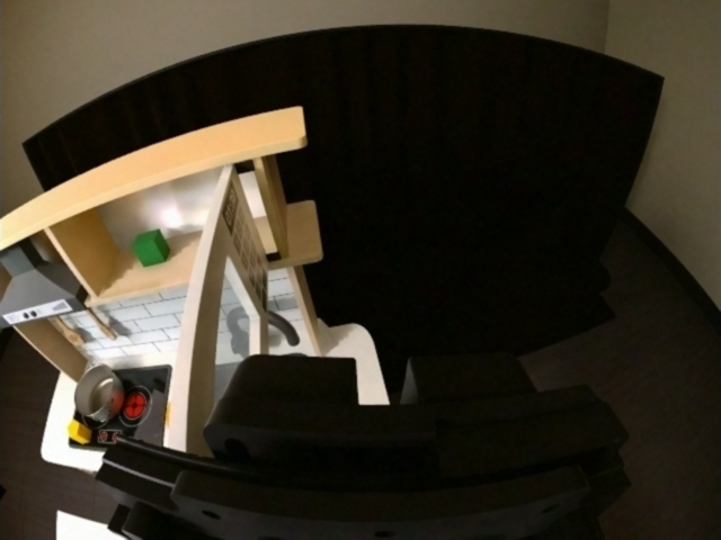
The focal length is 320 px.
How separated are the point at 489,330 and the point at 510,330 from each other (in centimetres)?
9.4

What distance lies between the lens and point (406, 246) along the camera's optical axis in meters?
1.563

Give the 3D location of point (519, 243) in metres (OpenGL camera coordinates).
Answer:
(0.829, 0.138, -1.502)

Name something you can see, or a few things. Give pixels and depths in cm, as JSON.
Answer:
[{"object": "silver pot", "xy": [100, 393], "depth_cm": 48.5}, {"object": "green block", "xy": [151, 248], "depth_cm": 34.3}, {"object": "faucet", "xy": [281, 321], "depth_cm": 46.6}]

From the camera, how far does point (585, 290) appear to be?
1271 millimetres

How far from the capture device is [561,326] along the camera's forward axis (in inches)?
45.31

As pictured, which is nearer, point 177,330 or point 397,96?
point 177,330

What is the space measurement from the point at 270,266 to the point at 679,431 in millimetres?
1591

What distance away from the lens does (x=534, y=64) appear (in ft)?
2.945

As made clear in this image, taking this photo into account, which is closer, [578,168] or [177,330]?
[177,330]

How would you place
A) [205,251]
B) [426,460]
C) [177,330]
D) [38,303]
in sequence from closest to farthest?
1. [426,460]
2. [205,251]
3. [38,303]
4. [177,330]

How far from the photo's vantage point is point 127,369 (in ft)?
1.744

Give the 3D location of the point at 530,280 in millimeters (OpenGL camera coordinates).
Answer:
(802, -51, -1353)

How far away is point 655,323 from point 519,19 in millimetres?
1748

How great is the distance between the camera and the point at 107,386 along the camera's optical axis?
498mm

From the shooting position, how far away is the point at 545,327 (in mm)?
1159

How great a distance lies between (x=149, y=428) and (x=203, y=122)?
0.964m

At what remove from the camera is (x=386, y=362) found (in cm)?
112.9
